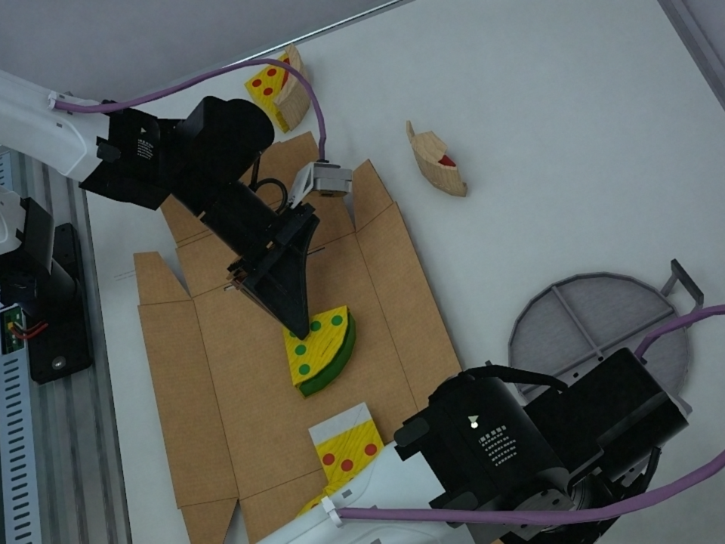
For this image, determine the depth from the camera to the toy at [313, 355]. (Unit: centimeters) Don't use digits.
One hundred six centimetres
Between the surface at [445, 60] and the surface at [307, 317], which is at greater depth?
The surface at [445, 60]
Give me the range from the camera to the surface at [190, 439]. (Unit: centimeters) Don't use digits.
One hundred seven centimetres
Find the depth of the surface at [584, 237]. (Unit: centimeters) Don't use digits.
One hundred nine centimetres
